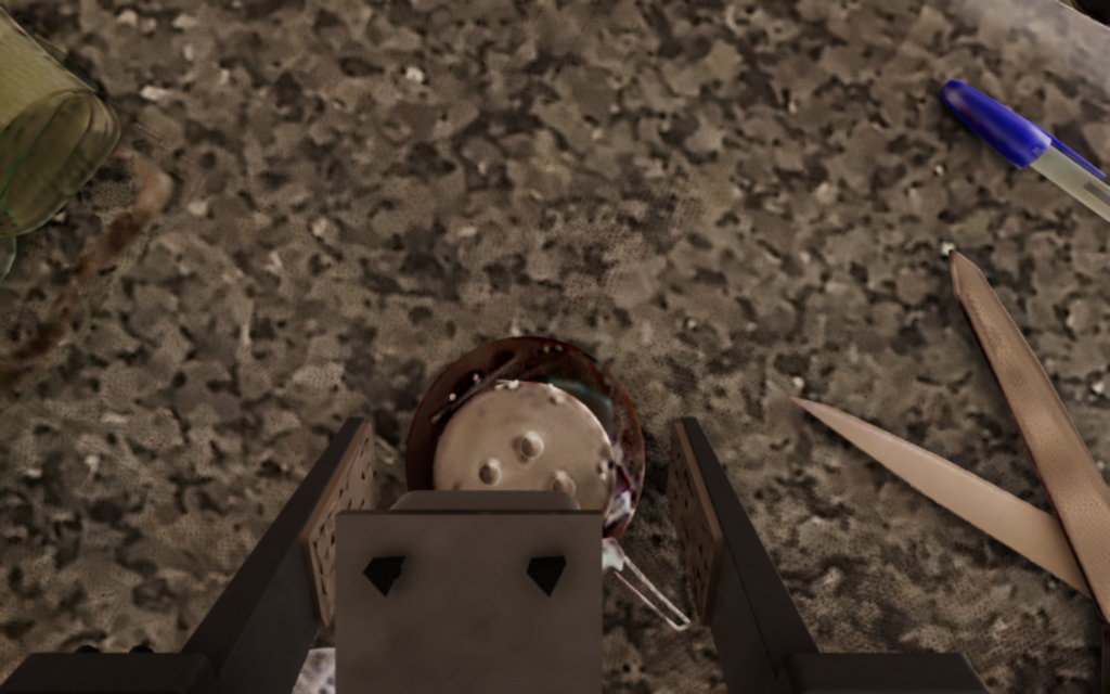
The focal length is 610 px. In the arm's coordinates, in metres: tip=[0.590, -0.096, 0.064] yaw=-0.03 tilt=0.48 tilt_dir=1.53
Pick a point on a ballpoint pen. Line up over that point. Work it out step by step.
Ballpoint pen: at (1074, 174)
Going straight down, the gripper lands at: (525, 454)
Gap right in the image ≈ 0.167 m
Gap up in the image ≈ 0.085 m
Image right, in the arm's axes = (cos(yaw), sin(yaw)) = (cos(-0.03), sin(-0.03)) = (1.000, -0.030)
Image up, in the arm's axes = (-sin(yaw), cos(yaw)) = (0.030, 1.000)
Move = gap right * image right + gap up * image up = 0.167 * (1.000, -0.030) + 0.085 * (0.030, 1.000) = (0.170, 0.080) m
New position = tip + move = (0.590, -0.096) + (0.170, 0.080) = (0.760, -0.016) m
Length of the move = sqrt(0.170^2 + 0.080^2) = 0.188 m
Lined up before the move (within 0.02 m)? 0.188 >= 0.02, so no
